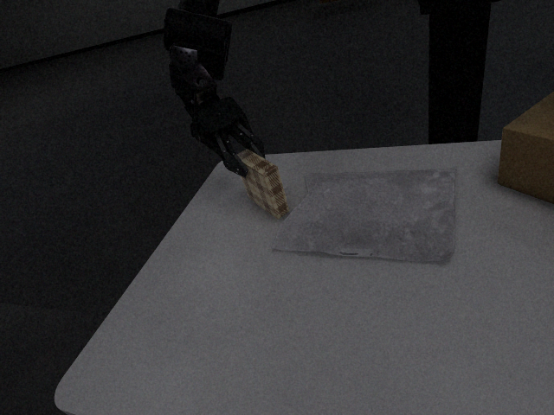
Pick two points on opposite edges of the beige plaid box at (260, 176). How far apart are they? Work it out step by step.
True size: about 11.8 cm
Opposite edges: (254, 153), (271, 215)
Apparent size = sqrt((271 - 254)^2 + (215 - 153)^2) = 64 px
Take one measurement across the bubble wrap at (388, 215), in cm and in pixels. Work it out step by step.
True size: about 26.9 cm
Opposite edges: (289, 215), (455, 215)
Apparent size = 455 - 289 = 166 px
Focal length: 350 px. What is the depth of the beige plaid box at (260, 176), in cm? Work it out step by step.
Depth = focal length * true size / apparent size = 350 * 11.8 / 64 = 64.5 cm
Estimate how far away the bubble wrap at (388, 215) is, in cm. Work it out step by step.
Depth = focal length * true size / apparent size = 350 * 26.9 / 166 = 56.7 cm
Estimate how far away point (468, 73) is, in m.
1.03
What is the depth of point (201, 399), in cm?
42.1
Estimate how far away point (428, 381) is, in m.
0.37
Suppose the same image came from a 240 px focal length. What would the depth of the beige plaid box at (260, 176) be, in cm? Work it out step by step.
Depth = focal length * true size / apparent size = 240 * 11.8 / 64 = 44.2 cm
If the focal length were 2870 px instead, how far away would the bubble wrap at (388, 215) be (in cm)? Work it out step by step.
Depth = focal length * true size / apparent size = 2870 * 26.9 / 166 = 465.1 cm
